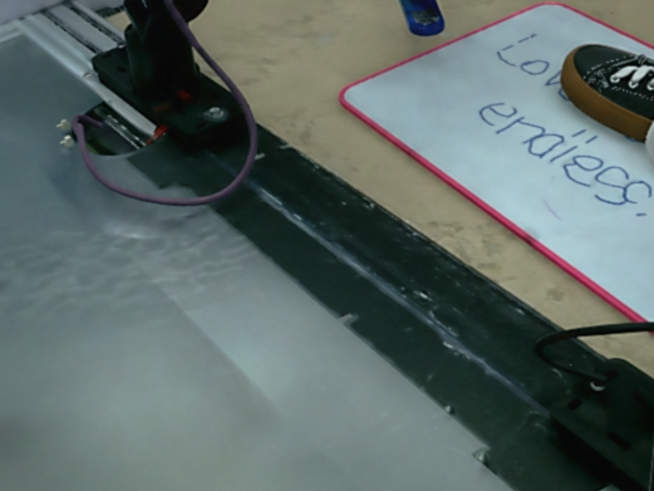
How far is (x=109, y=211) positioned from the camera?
2.649 ft

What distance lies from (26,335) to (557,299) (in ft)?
1.31

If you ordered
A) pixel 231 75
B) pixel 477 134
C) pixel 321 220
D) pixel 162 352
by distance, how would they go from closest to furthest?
pixel 162 352
pixel 321 220
pixel 477 134
pixel 231 75

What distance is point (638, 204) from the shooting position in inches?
30.43

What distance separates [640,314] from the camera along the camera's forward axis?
26.87 inches

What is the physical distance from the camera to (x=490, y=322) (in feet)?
2.25

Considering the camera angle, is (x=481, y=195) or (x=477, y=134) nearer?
(x=481, y=195)

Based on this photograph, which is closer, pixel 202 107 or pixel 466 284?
pixel 466 284

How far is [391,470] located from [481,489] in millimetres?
56

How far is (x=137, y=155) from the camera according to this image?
86.8 centimetres

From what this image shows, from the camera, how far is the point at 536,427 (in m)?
0.61

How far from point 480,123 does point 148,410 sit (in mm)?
417

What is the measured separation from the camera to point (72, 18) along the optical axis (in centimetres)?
109.5

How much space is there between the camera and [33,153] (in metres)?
0.88

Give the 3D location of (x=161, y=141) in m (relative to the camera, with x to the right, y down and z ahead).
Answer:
(-0.157, -0.099, 0.883)

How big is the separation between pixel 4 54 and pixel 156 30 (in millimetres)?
288

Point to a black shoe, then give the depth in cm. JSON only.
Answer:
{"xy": [606, 75], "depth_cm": 84.9}

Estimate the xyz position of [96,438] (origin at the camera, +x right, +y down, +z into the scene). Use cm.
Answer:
(-15.4, 12.9, 62.5)
